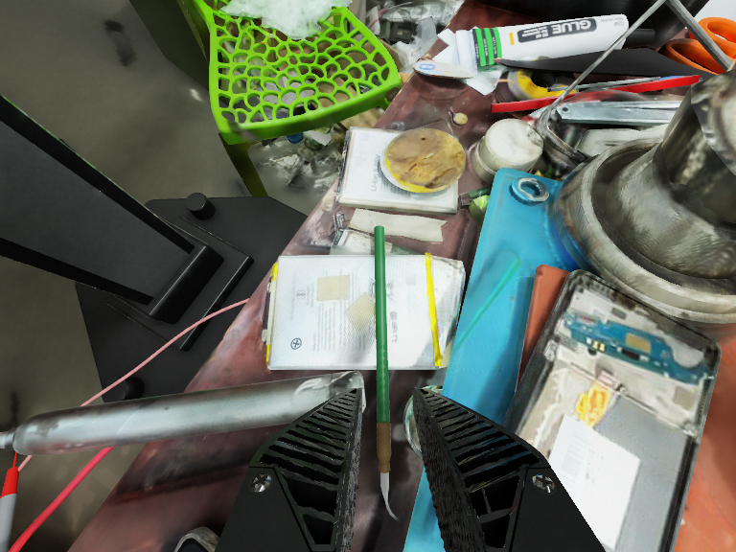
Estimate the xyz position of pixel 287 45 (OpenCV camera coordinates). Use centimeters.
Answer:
(-20.4, -58.7, 77.6)

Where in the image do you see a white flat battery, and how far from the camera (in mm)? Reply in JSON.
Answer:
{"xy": [328, 297], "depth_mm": 177}

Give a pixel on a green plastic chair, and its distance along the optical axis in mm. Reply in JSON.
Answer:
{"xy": [291, 125], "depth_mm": 694}

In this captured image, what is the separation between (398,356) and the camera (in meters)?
0.17

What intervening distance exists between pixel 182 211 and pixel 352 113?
492 mm

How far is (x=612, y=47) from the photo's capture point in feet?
0.63

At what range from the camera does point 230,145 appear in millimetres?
699

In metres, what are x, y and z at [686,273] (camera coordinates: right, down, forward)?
(0.149, -0.001, 0.143)

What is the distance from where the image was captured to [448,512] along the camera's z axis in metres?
0.08

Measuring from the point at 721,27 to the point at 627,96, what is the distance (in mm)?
171

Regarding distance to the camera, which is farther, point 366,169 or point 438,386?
point 366,169

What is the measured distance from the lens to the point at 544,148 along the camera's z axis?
0.663ft

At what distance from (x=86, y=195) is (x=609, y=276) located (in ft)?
1.83

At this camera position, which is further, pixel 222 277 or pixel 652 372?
pixel 222 277

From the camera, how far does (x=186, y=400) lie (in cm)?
15.3

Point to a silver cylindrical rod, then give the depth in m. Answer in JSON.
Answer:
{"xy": [185, 406], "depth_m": 0.150}

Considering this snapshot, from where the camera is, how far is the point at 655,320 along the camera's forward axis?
0.473 ft

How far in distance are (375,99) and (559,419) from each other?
754 mm

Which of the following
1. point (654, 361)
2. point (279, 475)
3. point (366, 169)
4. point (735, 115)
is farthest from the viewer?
point (366, 169)

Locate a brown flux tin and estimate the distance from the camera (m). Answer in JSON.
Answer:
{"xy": [420, 167], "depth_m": 0.204}

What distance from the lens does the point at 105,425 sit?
0.15 metres
